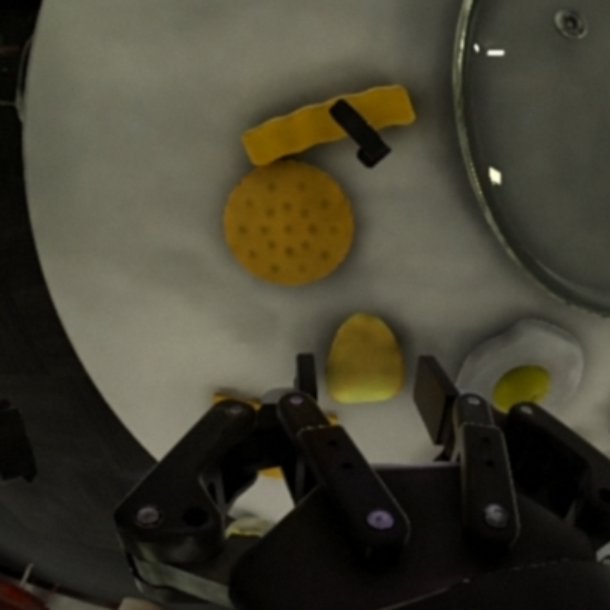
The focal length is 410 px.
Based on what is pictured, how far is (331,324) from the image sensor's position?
17.1 cm

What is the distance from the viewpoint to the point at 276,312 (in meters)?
0.17

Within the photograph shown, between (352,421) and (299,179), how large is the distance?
12.6 cm

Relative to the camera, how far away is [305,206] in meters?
0.14

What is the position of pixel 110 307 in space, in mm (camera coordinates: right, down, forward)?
(-90, -1, 173)

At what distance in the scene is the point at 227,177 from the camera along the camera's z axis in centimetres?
14.0

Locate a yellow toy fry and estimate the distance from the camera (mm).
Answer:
(270, 135), 120 mm

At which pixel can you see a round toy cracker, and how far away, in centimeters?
(310,239), 14.6 centimeters

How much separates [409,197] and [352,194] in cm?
2.0

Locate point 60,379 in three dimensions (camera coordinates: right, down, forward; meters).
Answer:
(-0.870, 0.240, 1.248)

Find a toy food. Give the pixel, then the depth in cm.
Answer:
(367, 351), 16.6 cm

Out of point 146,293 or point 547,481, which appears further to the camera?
point 146,293

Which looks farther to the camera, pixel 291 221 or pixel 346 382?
pixel 346 382

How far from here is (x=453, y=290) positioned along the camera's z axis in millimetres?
157

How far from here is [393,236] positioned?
0.485 feet

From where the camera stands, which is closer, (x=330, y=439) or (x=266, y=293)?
(x=330, y=439)

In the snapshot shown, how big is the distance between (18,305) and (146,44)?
1.29 meters

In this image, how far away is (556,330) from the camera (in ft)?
0.51

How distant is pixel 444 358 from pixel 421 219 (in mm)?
67

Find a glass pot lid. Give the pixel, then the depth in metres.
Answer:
(571, 72), 0.088 metres

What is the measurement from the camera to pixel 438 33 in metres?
0.11
